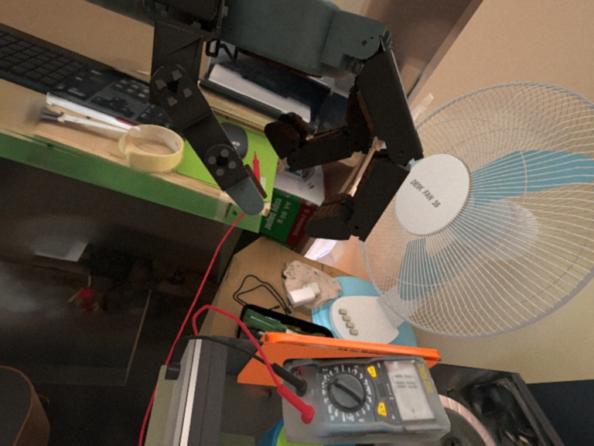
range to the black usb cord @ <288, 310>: 25.9 inches
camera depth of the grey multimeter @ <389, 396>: 10.4 inches
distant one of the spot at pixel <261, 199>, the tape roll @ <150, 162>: The tape roll @ <150, 162>
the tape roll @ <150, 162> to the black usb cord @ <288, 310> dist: 16.1 inches
